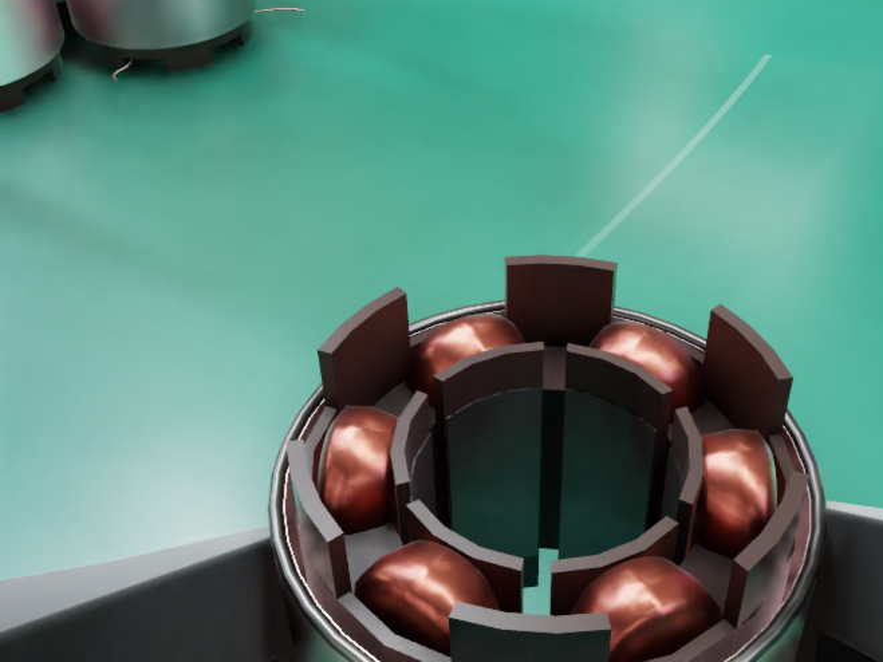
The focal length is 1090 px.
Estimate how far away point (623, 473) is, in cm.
10.2
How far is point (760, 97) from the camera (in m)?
0.253
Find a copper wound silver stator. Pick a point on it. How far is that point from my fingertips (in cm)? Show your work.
Where the fingertips would meet: at (541, 577), depth ≈ 10.4 cm
Copper wound silver stator: at (505, 400), depth ≈ 10.0 cm
Ahead = object depth - fingertip depth = 10.0 - 10.4 = -0.4 cm
Right of the fingertips ≈ -0.3 cm
Down from the fingertips ≈ -1.7 cm
Distance = √(ahead² + right² + down²) = √((-0.4)² + (-0.3)² + (-1.7)²) = 1.8 cm
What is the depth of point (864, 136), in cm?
23.9
